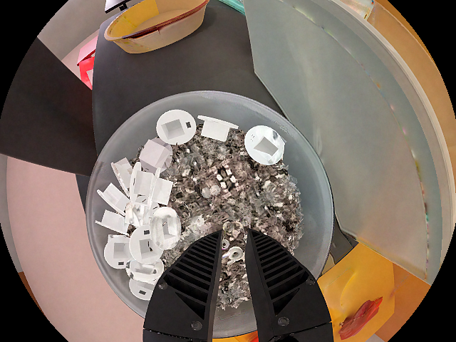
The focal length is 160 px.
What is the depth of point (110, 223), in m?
0.115
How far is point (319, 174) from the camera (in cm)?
12.2
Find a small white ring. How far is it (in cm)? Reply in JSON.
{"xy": [239, 254], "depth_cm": 9.5}
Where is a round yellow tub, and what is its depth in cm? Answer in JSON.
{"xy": [144, 17], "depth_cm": 20.9}
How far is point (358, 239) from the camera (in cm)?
11.4
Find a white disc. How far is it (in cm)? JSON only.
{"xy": [268, 153], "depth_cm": 14.5}
